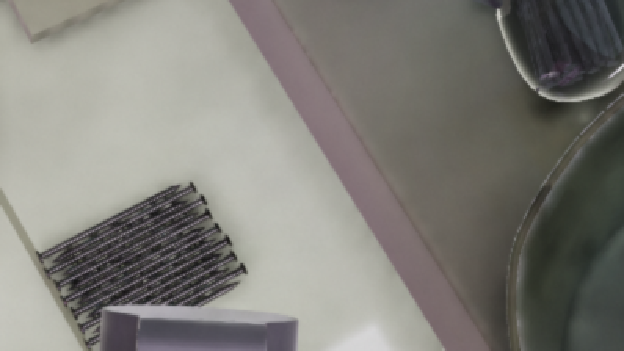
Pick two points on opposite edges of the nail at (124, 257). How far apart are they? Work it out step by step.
Real span ≈ 7.1 cm
Edge pixels: (73, 283), (211, 213)
Span in the image = √((211 − 73)² + (283 − 213)²) = 155 px
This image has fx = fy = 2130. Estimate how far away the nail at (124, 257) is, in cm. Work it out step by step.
Distance from the camera = focal length × real span ÷ span in the image = 2130 × 7.1 ÷ 155 = 97.6 cm
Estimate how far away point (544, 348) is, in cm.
89.1
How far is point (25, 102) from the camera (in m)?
1.000
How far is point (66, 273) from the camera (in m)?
0.970
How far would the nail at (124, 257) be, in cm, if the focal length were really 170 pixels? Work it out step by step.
Distance from the camera = focal length × real span ÷ span in the image = 170 × 7.1 ÷ 155 = 7.8 cm
